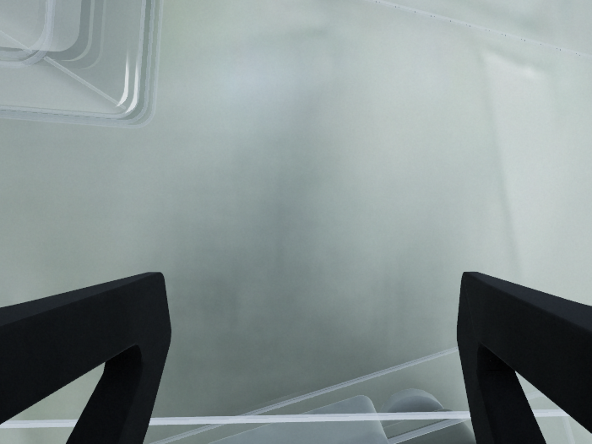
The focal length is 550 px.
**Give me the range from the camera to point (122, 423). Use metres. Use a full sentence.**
In camera coordinates, point (122, 423) has a depth of 0.085 m.

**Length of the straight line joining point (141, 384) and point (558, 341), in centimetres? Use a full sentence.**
As the crow flies, point (141, 384) to point (558, 341) is 6.4 cm.

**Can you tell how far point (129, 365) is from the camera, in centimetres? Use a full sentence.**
Measured from the camera, point (129, 365) is 9.1 cm away.

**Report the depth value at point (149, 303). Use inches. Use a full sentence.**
Looking through the camera, point (149, 303) is about 3.7 in away.

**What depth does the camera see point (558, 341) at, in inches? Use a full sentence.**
The estimated depth of point (558, 341) from the camera is 2.2 in.

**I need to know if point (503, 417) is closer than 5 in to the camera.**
yes

